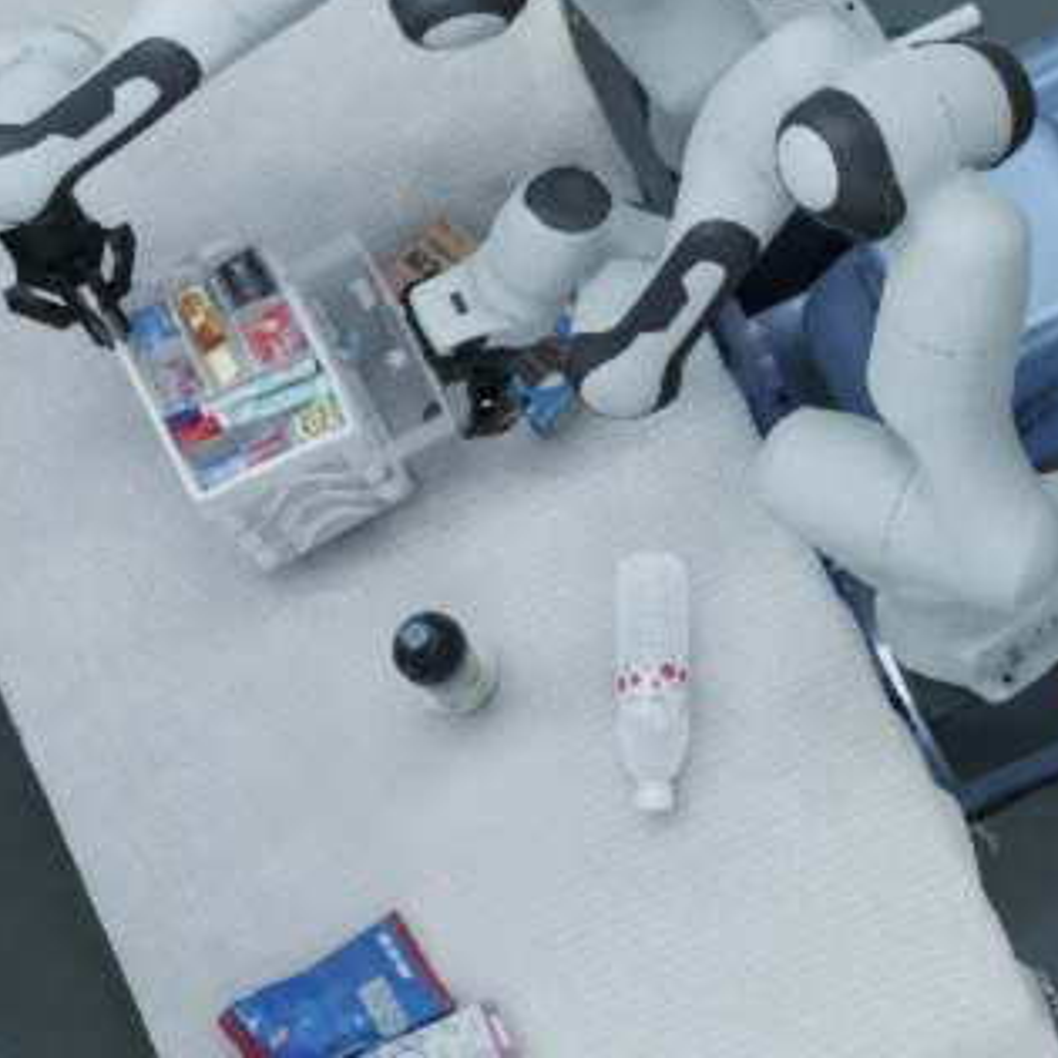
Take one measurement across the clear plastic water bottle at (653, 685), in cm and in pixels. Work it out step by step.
Real size ≈ 19.8 cm
Opposite edges: (653, 555), (653, 782)
Apparent size = 782 − 555 = 227 px
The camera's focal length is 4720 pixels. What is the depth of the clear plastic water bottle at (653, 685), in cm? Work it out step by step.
Depth = focal length × real size ÷ apparent size = 4720 × 19.8 ÷ 227 = 411.7 cm
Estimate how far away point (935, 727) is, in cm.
412.7
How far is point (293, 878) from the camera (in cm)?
417.4
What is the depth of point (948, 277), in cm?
355.9
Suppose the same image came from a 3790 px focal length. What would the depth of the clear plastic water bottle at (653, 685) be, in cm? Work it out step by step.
Depth = focal length × real size ÷ apparent size = 3790 × 19.8 ÷ 227 = 330.6 cm
